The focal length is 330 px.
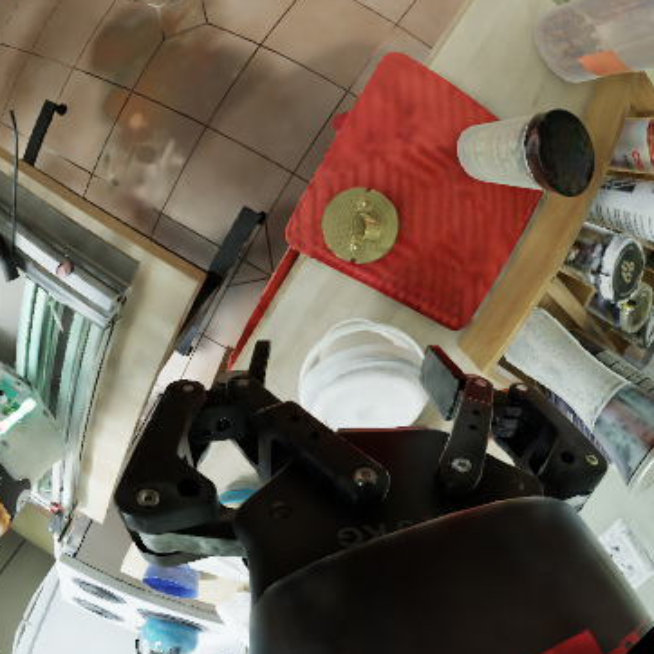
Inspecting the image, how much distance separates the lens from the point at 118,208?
100.0cm

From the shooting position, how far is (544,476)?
0.262ft

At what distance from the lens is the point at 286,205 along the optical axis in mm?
1065

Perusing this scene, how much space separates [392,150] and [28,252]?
0.353 meters

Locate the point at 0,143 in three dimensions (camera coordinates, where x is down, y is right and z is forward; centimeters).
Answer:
(-80.5, -148.3, 77.1)

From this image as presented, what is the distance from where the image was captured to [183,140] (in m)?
0.929

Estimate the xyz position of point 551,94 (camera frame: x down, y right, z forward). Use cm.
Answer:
(-20.9, 21.6, 19.9)

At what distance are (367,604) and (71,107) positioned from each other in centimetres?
154.4

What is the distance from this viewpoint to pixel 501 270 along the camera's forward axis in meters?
0.263

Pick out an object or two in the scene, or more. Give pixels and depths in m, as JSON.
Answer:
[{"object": "gold coffee filter press", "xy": [374, 228], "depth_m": 0.207}, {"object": "salt grinder", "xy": [539, 345], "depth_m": 0.243}, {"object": "spice jar", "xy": [635, 143], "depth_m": 0.162}, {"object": "red mat", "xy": [436, 214], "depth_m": 0.239}, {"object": "large jar", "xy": [573, 55], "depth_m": 0.148}]

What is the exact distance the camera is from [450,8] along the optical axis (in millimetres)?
763

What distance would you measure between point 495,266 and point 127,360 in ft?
1.313

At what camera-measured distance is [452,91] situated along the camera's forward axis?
0.198 m

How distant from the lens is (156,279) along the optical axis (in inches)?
11.67

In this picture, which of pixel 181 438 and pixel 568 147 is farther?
pixel 568 147

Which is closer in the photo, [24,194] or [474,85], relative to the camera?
[474,85]

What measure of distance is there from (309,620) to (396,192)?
0.819 ft

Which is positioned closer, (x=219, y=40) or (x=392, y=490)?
(x=392, y=490)
